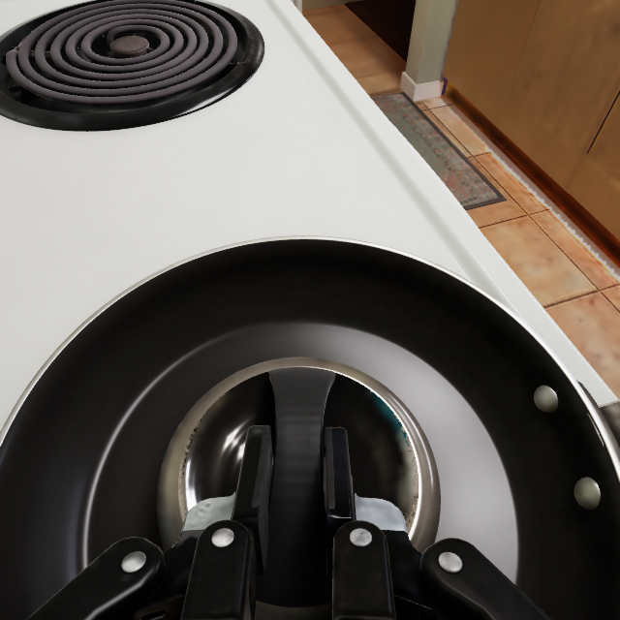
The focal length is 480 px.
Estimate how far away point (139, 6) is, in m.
0.47
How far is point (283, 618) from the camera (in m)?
0.13
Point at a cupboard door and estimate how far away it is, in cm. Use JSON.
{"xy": [500, 28], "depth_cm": 164.3}
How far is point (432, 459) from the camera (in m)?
0.16
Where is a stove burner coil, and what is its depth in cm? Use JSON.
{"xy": [128, 65], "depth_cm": 39.4}
